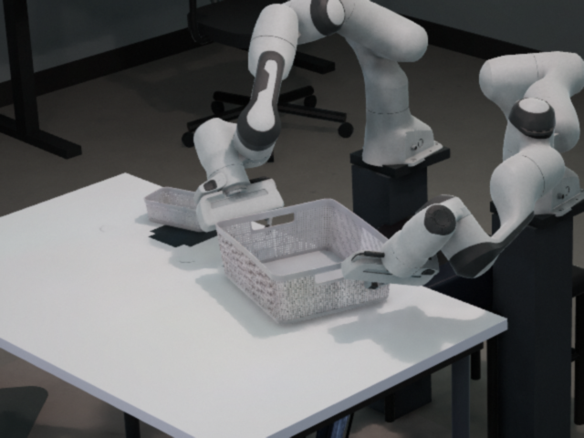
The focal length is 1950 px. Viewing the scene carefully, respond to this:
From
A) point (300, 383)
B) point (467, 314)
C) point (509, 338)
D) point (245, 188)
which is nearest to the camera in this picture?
point (300, 383)

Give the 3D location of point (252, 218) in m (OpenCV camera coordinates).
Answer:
(-0.090, -0.001, 4.397)

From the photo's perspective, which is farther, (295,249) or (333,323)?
(295,249)

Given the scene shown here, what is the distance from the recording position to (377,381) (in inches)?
153.07

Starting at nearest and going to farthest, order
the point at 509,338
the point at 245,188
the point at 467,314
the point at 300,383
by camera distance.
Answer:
the point at 300,383
the point at 467,314
the point at 245,188
the point at 509,338

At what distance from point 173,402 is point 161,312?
422 millimetres

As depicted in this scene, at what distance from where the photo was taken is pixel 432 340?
159.29 inches

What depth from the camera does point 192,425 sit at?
3755mm

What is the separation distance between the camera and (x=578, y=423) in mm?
5230

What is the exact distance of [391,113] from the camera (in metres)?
5.013

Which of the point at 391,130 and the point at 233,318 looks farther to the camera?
the point at 391,130

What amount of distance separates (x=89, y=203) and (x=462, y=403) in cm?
114.6

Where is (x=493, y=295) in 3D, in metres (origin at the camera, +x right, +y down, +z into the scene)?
(0.502, 0.190, 4.862)

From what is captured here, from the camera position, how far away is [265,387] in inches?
153.07

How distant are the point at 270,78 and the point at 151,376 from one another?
864mm

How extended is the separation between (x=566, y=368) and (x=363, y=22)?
3.308 feet

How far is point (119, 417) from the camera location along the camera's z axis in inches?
212.24

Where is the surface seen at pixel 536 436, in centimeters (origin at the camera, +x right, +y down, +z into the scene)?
(61.4, 54.8, 490.7)

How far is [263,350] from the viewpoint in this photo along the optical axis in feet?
13.249

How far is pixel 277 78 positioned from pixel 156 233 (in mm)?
483

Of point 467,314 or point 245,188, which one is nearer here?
point 467,314

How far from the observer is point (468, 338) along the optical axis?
405.1cm

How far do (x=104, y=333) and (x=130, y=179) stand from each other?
0.894 metres
